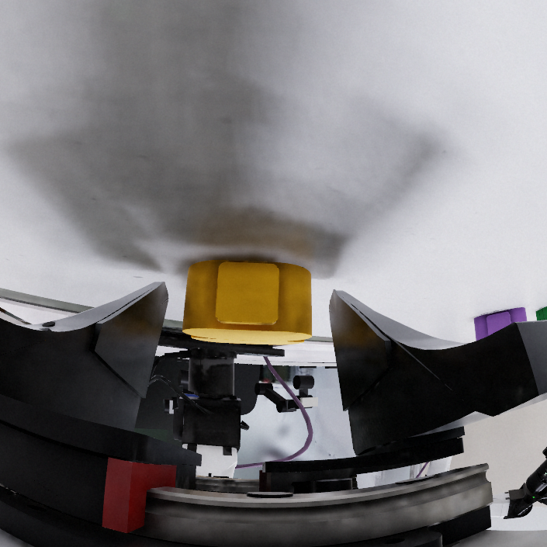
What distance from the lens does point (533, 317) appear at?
1.036ft

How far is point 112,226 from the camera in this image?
0.106m

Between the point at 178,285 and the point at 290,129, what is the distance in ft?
0.453

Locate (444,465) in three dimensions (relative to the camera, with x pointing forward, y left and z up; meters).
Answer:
(0.564, -0.428, -0.476)

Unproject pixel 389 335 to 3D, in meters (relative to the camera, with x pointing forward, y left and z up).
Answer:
(0.086, -0.035, -0.019)

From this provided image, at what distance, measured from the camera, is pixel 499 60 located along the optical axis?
0.119 ft

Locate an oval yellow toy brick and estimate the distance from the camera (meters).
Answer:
(284, 312), 0.132 meters

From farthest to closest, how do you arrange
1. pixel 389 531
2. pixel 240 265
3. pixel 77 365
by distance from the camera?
1. pixel 240 265
2. pixel 77 365
3. pixel 389 531

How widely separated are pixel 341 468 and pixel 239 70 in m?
0.093

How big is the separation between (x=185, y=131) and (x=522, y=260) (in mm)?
173

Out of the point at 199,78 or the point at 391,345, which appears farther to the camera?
the point at 391,345

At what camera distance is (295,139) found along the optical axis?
2.58 inches

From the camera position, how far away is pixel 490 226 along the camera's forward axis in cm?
9.8

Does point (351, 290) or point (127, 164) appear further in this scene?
point (351, 290)

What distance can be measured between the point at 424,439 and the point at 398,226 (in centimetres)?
7.3

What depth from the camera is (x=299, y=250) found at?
0.127 metres

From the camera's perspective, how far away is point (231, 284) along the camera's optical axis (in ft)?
0.422

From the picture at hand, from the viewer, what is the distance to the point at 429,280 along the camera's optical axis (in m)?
0.162
